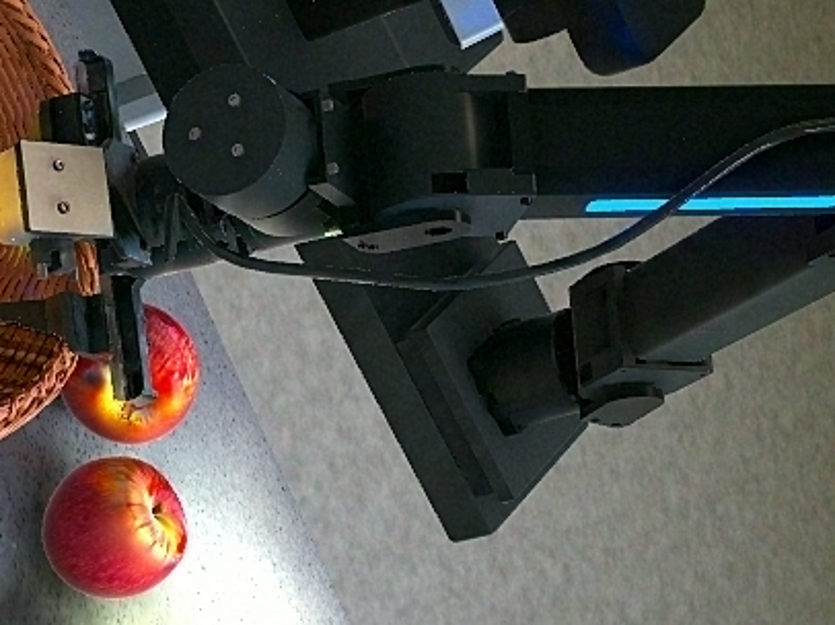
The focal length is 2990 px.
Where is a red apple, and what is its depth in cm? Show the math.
Pixel: (132, 535)
Edges: (49, 560), (176, 497)
Span in pixels = √((176 − 49)² + (560 − 497)²) = 142 px
Physical span ≈ 7.7 cm
Distance from the camera = focal length × physical span ÷ span in pixels = 2990 × 7.7 ÷ 142 = 162.1 cm
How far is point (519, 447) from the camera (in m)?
1.79
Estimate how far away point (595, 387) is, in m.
1.69
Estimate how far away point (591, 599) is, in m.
3.37
